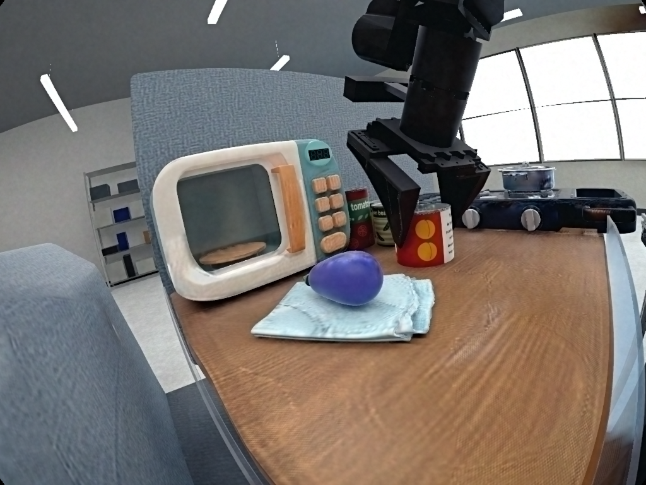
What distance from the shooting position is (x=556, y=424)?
0.201 ft

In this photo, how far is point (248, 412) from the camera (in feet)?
0.365

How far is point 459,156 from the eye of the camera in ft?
0.740

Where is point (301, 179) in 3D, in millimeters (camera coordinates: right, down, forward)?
(-24, -70, 302)

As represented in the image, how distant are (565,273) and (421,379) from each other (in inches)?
6.74

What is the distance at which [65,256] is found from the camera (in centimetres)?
25.2

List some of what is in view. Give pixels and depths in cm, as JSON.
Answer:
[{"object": "purple eggplant", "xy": [344, 269], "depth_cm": 17.9}, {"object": "silver pan", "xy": [536, 183], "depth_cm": 30.7}, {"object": "toy microwave", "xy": [267, 233], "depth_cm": 29.3}]

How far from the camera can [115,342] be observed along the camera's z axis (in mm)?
244

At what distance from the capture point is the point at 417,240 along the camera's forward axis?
10.21 inches

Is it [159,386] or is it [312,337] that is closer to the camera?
[312,337]

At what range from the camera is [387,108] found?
573mm

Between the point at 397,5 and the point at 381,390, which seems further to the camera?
the point at 397,5

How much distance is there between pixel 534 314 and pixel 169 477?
32.7 cm

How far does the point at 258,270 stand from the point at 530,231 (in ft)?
1.161

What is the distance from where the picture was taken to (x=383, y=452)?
79 mm

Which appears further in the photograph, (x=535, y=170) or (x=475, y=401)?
(x=535, y=170)

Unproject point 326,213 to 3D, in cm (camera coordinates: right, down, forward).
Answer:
(0.4, -3.4, 32.7)

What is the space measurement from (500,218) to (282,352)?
1.131ft
